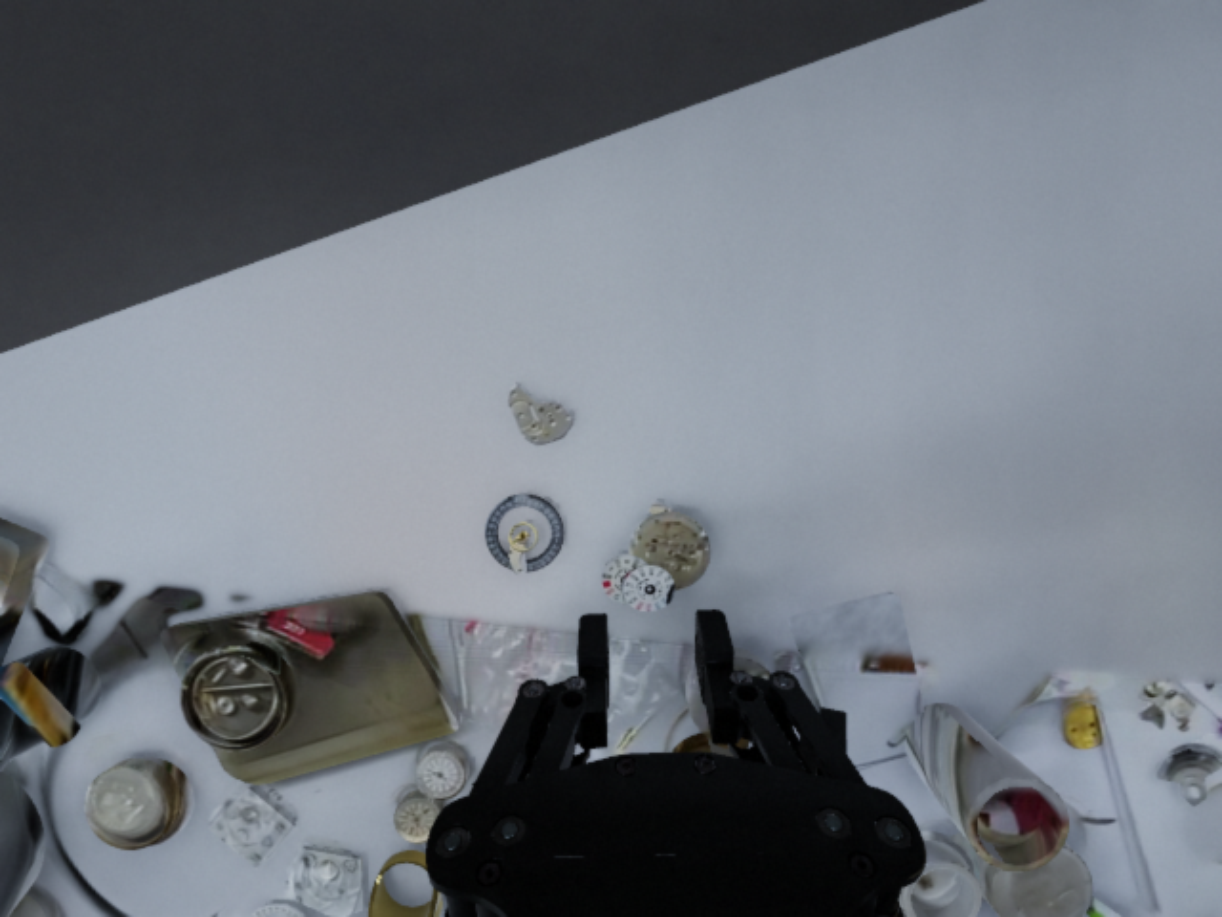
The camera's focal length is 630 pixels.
For my lab report, what is the width of the olive tray? [mm] Number only.
55
Next: overall length of the olive tray. [mm] Number only.
78
How far is the short round cylinder @ (136, 797) from me, looking through this camera? [mm] Number only.
205
